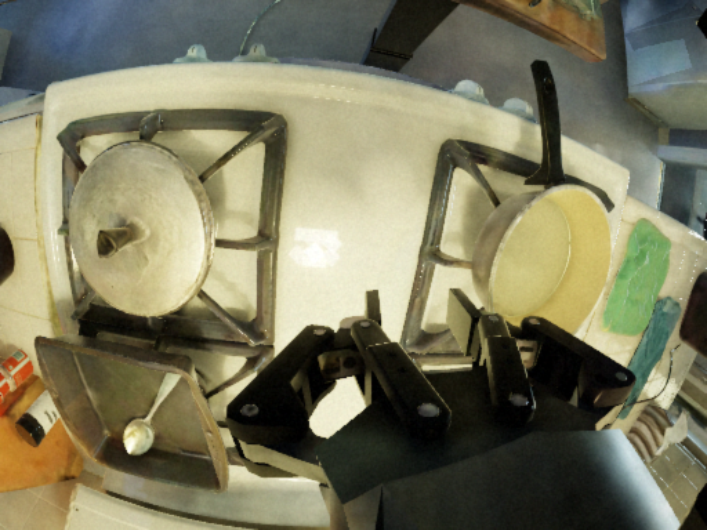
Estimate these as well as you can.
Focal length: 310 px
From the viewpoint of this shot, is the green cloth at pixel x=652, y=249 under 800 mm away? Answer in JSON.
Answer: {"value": true}
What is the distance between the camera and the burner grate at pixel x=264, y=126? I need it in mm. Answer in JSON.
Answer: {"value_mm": 224}
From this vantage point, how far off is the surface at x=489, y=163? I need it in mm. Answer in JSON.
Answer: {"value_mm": 281}
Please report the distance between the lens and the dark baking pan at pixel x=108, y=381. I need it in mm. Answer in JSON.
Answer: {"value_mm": 274}
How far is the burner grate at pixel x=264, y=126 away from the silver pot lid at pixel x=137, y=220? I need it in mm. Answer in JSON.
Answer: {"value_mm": 130}
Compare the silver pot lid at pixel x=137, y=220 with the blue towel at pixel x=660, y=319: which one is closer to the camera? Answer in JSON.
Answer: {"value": "silver pot lid"}
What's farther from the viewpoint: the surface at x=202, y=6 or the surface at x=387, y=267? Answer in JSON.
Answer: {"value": "surface at x=202, y=6"}
